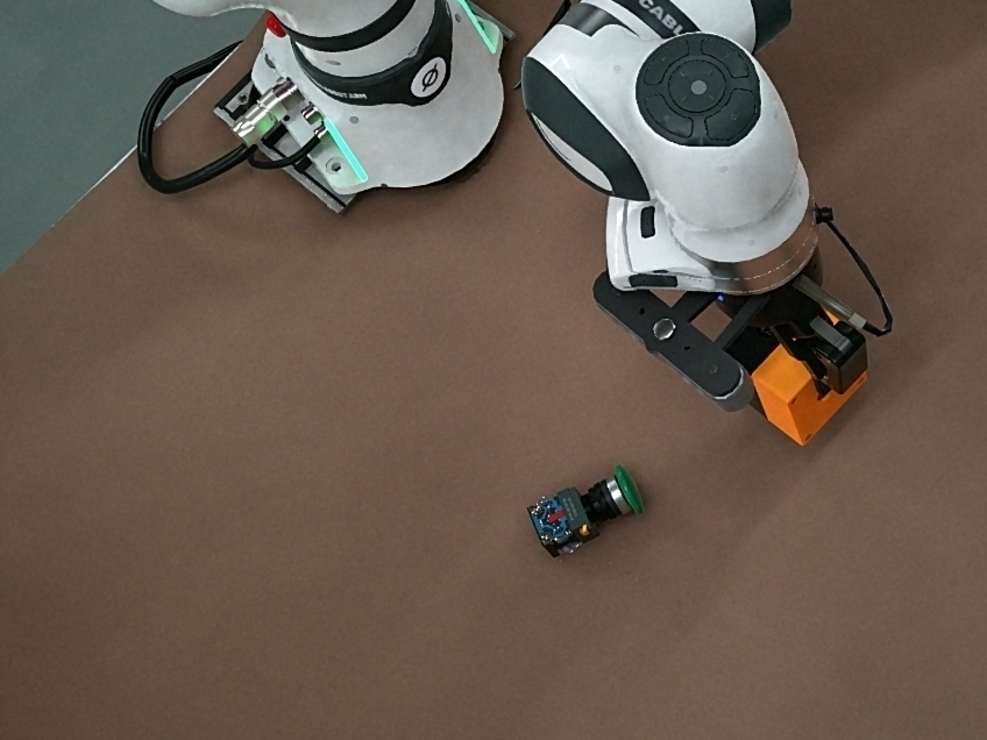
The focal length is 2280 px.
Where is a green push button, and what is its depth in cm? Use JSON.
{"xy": [561, 520], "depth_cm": 164.9}
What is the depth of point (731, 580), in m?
1.632
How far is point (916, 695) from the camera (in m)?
1.564
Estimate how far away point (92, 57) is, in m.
2.966
